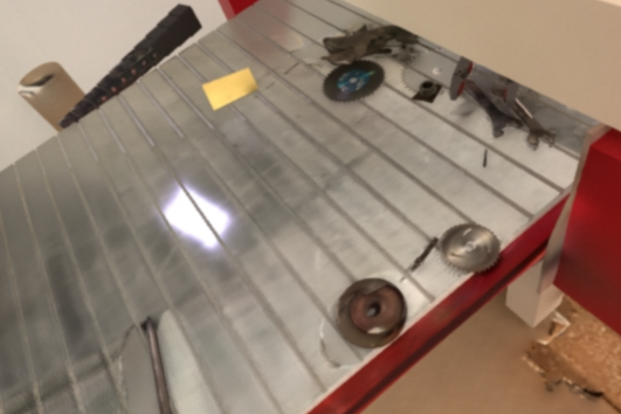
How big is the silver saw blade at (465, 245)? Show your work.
Actual size ~ 11.4 cm
Opposite edges: (444, 235), (496, 261)
Size in pixels = sqrt((496 - 444)**2 + (261 - 235)**2) = 58 px
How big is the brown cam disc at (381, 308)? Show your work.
Actual size ~ 10.6 cm
Opposite edges: (350, 316), (404, 304)
Size in pixels = sqrt((404 - 350)**2 + (316 - 304)**2) = 55 px
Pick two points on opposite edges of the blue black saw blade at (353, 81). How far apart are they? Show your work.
Actual size ~ 18.9 cm
Opposite edges: (322, 93), (384, 70)
Size in pixels = sqrt((384 - 322)**2 + (93 - 70)**2) = 66 px
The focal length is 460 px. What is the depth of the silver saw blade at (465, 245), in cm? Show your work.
Distance = focal length * actual size / size in pixels = 460 * 11.4 / 58 = 90.4 cm
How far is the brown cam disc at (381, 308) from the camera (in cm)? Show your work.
Distance = focal length * actual size / size in pixels = 460 * 10.6 / 55 = 88.7 cm
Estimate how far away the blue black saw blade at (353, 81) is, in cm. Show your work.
Distance = focal length * actual size / size in pixels = 460 * 18.9 / 66 = 131.7 cm
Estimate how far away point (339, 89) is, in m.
1.337
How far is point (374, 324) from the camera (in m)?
0.871
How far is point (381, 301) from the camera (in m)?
0.895
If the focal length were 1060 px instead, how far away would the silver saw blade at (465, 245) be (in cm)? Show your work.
Distance = focal length * actual size / size in pixels = 1060 * 11.4 / 58 = 208.3 cm
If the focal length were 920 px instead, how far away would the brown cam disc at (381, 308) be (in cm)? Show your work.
Distance = focal length * actual size / size in pixels = 920 * 10.6 / 55 = 177.3 cm
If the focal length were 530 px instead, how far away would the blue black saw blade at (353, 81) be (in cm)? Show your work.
Distance = focal length * actual size / size in pixels = 530 * 18.9 / 66 = 151.8 cm
